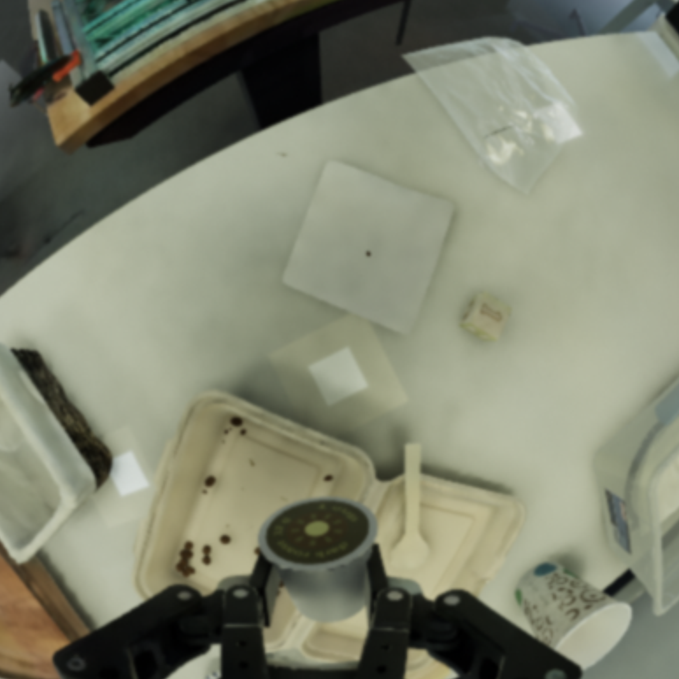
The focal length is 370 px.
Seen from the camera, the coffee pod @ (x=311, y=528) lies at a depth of 14.2 centimeters.
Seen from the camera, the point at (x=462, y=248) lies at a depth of 31.5 centimeters.
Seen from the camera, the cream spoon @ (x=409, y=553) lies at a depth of 30.3 centimeters.
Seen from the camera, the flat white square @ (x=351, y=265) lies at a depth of 31.1 centimeters.
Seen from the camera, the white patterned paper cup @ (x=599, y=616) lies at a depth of 23.6 centimeters.
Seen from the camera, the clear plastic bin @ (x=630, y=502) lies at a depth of 24.8 centimeters.
